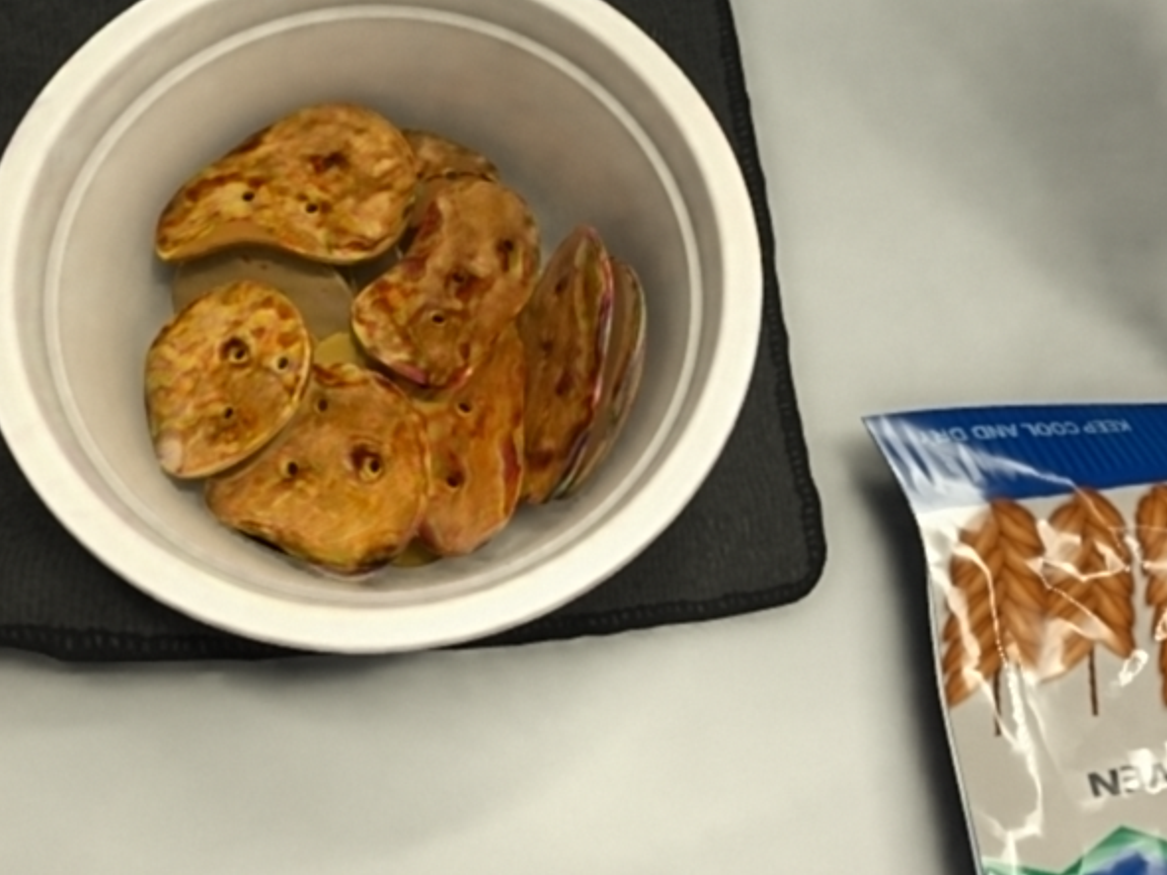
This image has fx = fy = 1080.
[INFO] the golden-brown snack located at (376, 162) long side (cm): 5.2
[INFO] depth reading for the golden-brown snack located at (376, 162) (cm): 25.0
